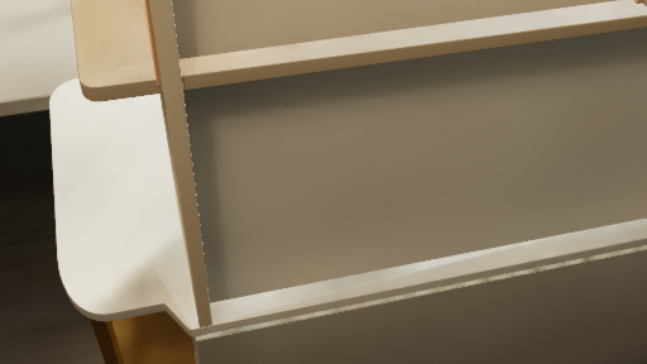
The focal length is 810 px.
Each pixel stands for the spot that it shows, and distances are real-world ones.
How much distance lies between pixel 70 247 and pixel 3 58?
0.406 m

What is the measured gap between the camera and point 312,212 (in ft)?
1.891

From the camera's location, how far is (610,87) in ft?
1.805

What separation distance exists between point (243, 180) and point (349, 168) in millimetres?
73

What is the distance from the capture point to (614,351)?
89.3 centimetres

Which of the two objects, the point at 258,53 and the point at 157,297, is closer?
the point at 258,53

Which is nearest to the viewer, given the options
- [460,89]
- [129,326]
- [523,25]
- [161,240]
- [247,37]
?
[247,37]

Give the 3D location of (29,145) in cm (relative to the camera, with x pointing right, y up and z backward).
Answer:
(-52.5, 6.4, -144.0)

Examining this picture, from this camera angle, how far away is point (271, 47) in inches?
17.09

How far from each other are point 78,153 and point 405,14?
1.285 feet

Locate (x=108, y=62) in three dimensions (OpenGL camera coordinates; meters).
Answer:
(-0.112, 0.062, -0.420)

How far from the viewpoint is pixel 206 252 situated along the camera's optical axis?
0.581m

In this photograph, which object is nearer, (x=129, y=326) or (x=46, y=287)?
(x=129, y=326)

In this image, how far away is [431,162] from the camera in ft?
1.854

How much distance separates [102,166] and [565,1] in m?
0.428

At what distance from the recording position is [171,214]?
0.687 metres

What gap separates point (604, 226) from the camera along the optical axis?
705 millimetres

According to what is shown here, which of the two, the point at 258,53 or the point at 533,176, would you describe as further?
the point at 533,176

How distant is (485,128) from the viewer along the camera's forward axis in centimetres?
55.0

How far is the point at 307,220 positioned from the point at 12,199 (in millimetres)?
939

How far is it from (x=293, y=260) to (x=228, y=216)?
0.284 ft

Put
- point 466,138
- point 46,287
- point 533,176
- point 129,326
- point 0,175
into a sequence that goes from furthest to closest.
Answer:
point 0,175
point 46,287
point 129,326
point 533,176
point 466,138

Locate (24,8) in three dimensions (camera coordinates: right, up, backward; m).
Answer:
(-0.380, 0.221, -1.025)
